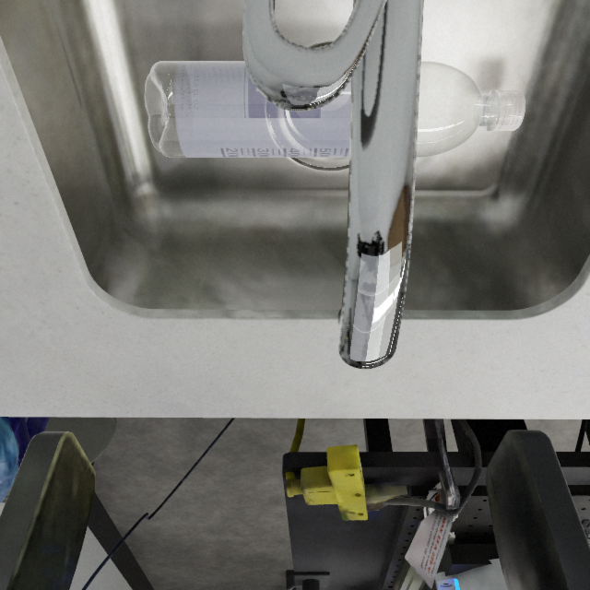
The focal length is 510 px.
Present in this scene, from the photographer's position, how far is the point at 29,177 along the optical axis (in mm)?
327

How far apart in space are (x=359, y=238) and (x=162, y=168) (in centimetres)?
35.0

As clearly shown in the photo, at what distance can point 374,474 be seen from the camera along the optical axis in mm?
587

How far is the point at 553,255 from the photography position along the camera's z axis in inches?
17.54

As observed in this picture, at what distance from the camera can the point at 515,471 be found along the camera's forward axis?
0.317 feet

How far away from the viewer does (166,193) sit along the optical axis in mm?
511

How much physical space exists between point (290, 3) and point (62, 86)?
181 mm

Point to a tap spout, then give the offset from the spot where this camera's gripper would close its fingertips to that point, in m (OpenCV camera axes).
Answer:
(384, 280), offset (0.035, -0.029, 0.080)

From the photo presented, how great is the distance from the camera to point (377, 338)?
212mm

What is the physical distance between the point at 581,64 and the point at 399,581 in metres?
0.738

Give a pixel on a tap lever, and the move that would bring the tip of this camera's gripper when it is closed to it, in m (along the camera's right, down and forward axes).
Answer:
(303, 77), offset (0.003, -0.079, 0.015)

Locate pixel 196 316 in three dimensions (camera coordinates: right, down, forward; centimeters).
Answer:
(-8.1, 1.8, 42.1)

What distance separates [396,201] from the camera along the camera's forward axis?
188 millimetres

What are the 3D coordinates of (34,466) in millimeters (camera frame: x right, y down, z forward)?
(-47, 31, 93)

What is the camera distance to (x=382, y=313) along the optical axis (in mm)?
204

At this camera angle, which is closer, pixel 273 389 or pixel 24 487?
pixel 24 487

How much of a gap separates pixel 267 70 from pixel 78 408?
1.537ft

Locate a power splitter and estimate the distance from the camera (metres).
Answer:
(345,476), 0.532 metres

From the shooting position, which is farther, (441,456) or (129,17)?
(441,456)

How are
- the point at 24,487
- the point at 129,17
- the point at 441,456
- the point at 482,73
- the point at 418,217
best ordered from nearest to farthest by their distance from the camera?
1. the point at 24,487
2. the point at 129,17
3. the point at 482,73
4. the point at 418,217
5. the point at 441,456
